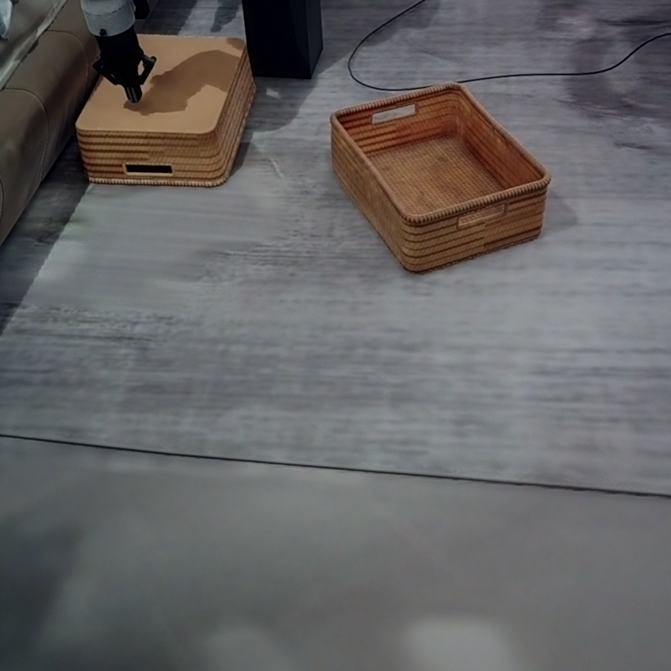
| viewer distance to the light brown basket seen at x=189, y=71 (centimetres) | 257 |
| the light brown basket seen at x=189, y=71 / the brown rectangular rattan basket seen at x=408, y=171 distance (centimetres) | 51 |
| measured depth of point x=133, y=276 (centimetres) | 227 |
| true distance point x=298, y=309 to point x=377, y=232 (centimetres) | 25 |
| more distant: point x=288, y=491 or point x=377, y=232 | point x=377, y=232 |
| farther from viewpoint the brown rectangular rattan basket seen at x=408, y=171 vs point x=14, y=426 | brown rectangular rattan basket seen at x=408, y=171 |
